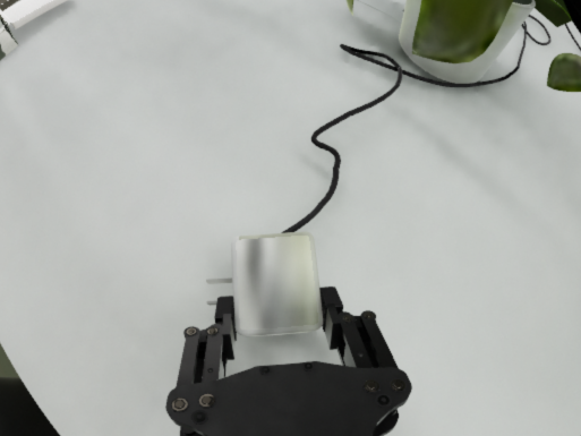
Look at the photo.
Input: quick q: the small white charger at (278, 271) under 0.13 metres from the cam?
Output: No.
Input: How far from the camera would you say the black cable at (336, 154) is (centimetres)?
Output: About 23.2 centimetres.
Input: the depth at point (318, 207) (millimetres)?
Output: About 205 millimetres.
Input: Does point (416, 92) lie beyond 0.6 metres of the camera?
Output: No.
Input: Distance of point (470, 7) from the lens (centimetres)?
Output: About 17.3 centimetres.
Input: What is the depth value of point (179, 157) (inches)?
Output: About 10.2 inches.
